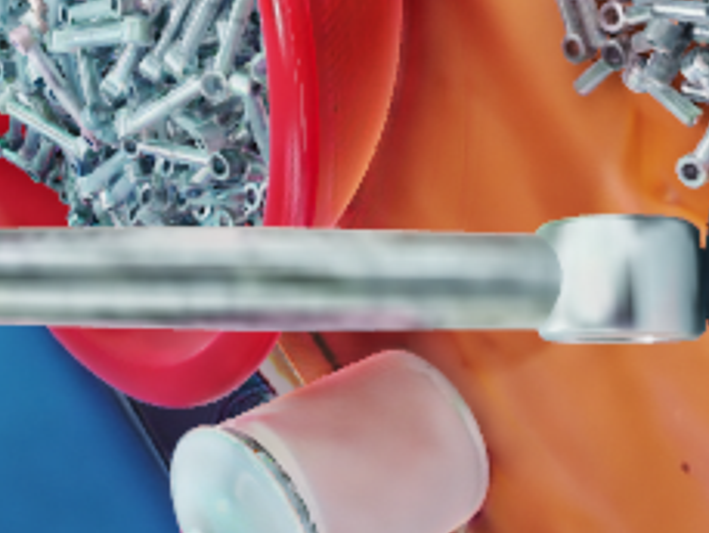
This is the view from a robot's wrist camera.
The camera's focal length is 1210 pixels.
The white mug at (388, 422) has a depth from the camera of 49.2 cm.
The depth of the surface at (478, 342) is 49.7 cm.
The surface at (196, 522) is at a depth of 48.5 cm.
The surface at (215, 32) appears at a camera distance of 39.7 cm.
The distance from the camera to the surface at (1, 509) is 54.8 cm.
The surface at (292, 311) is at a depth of 7.4 cm.
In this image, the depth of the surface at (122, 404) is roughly 59.3 cm.
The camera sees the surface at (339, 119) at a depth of 40.4 cm.
